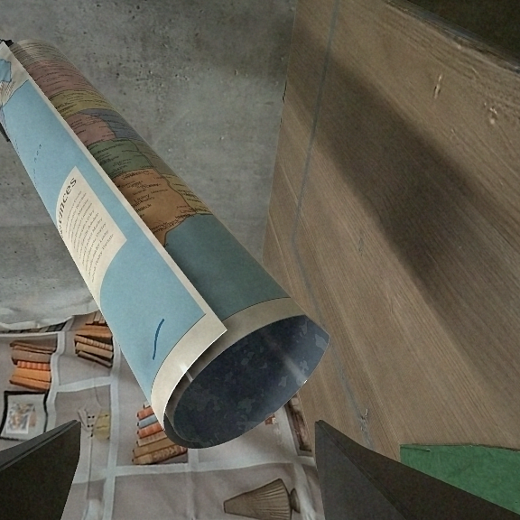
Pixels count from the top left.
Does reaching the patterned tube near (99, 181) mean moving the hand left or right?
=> With the gripper as reference, the patterned tube near (99, 181) sits to the left.
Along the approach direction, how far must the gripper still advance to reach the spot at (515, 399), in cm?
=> The forward offset of the spot at (515, 399) from the gripper's fingertips along the gripper's pointing direction is 19.7 centimeters.
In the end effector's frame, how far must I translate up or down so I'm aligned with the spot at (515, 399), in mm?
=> The up/down move of the end effector in its own frame that lines it up with the spot at (515, 399) is 26 millimeters down.
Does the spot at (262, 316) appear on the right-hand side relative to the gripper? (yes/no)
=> yes
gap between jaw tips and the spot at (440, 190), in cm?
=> The straight-line distance between the gripper tips and the spot at (440, 190) is 36.5 centimeters.
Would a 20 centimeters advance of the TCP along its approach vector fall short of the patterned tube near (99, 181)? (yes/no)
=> no
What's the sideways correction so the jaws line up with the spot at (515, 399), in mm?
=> The sideways correction needed to align the end effector with the spot at (515, 399) is 225 millimeters right.
